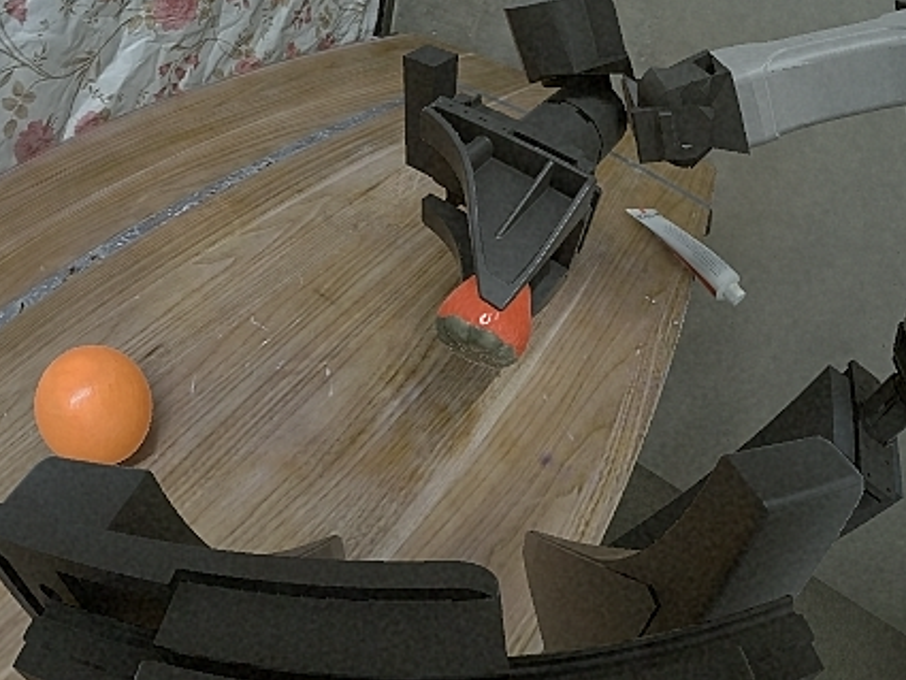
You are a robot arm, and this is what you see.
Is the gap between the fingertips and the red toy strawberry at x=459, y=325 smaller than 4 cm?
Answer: No
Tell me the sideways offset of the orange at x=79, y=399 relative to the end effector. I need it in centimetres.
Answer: 18.6 cm left
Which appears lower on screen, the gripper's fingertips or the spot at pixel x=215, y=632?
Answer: The spot at pixel x=215, y=632
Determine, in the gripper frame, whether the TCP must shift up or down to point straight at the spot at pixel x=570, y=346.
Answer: Down
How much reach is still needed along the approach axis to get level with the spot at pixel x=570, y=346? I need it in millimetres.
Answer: 253 mm
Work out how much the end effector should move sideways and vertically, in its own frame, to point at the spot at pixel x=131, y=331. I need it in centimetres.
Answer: 22.8 cm left and 1.9 cm down
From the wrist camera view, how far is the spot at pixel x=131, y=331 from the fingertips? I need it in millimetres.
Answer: 298 mm
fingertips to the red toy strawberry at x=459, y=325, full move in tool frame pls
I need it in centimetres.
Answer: 1.0 cm right, 4.6 cm up and 7.6 cm forward
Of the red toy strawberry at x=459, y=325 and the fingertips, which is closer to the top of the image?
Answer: The red toy strawberry at x=459, y=325
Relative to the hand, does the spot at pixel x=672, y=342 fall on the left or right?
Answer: Right
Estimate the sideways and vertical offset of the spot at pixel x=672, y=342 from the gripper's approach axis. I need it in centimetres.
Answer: 24.0 cm right and 6.5 cm down
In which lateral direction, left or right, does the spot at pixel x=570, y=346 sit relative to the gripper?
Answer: Right
